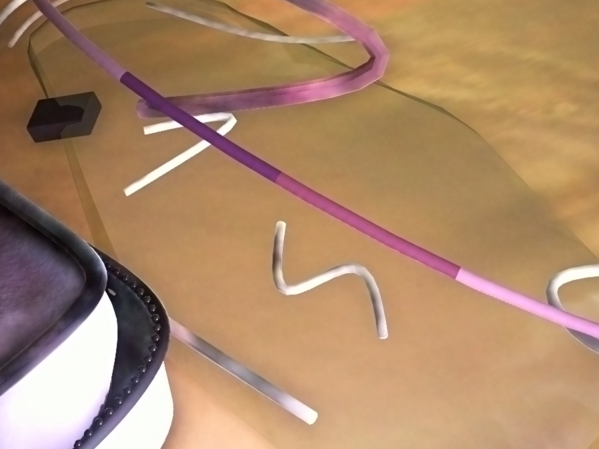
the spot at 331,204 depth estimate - 27 cm
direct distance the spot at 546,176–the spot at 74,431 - 13 cm
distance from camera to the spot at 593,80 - 38 cm
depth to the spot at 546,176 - 36 cm
